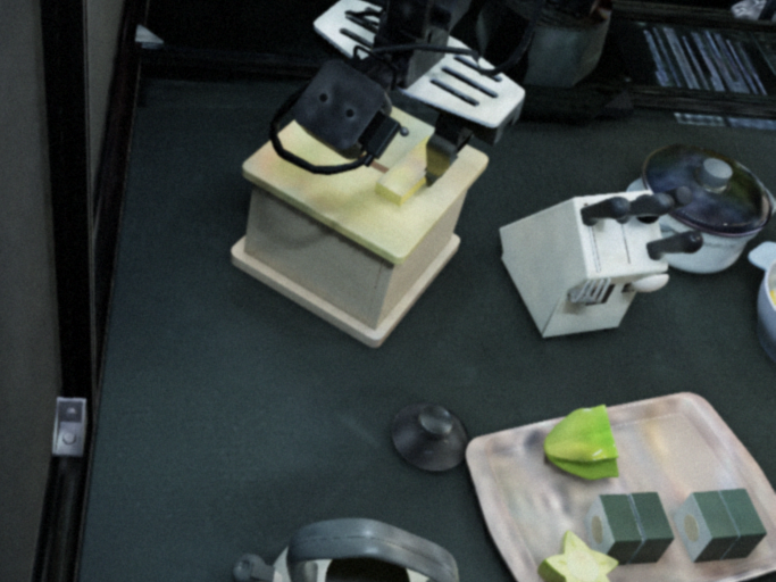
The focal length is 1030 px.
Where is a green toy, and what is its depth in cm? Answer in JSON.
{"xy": [583, 446], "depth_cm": 74.3}
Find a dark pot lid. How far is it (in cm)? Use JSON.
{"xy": [716, 198], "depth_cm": 91.4}
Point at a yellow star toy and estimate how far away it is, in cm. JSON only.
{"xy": [575, 559], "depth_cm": 68.2}
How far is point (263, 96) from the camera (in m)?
1.05
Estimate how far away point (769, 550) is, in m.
0.74
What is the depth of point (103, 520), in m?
0.69
